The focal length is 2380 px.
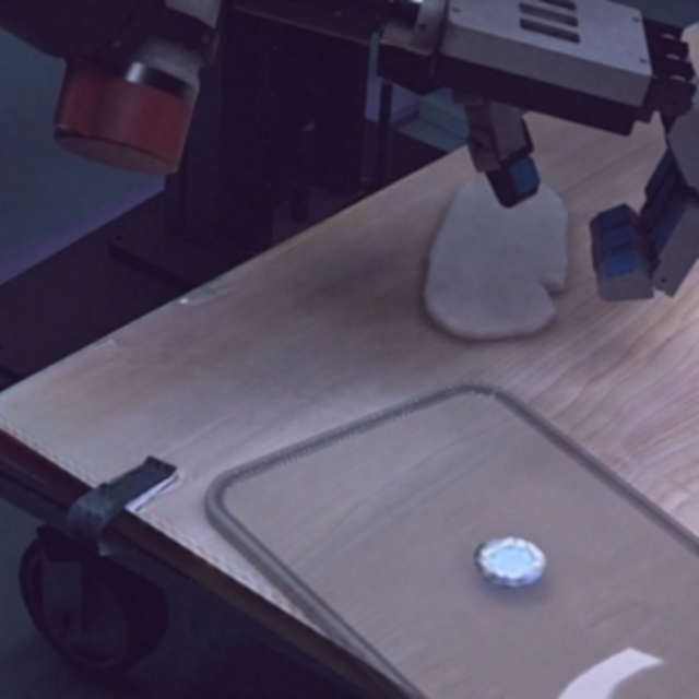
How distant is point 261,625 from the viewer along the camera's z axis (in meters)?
1.800

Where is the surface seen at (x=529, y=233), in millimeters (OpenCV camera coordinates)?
(114, -74, 1513)

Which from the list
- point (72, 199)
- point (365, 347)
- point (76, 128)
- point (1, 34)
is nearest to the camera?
point (76, 128)

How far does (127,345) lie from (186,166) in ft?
1.936

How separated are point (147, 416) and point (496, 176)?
25.5 cm

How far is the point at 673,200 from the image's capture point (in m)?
1.341

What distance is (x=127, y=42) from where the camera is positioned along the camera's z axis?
4.035 ft

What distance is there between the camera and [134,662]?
204.9 cm

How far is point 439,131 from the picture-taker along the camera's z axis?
297.0 cm

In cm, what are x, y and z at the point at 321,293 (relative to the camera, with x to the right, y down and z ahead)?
(-1.7, -3.4, 146.0)

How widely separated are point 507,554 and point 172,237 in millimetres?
816

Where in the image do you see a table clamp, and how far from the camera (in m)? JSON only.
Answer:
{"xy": [109, 494], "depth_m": 1.275}

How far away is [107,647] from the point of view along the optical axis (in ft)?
6.777

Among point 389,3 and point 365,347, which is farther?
point 365,347

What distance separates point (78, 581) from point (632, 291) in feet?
2.661

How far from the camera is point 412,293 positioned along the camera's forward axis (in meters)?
1.466

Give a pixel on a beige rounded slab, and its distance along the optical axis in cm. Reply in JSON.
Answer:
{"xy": [514, 248], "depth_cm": 149.7}

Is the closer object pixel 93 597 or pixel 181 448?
pixel 181 448

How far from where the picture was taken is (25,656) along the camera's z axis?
2.130 m
